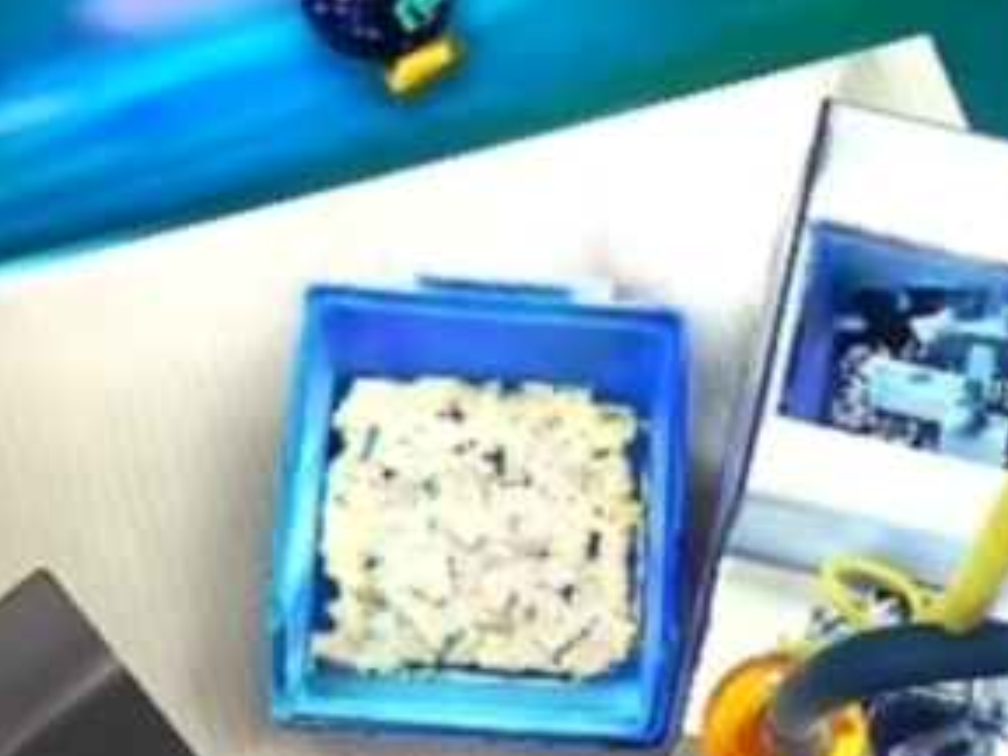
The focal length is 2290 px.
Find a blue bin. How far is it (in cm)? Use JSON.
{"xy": [390, 320], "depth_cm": 70.2}
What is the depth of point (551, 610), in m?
0.711
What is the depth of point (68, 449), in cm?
73.1
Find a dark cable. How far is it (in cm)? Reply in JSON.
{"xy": [908, 656], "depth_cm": 38.7}
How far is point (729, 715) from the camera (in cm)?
48.8
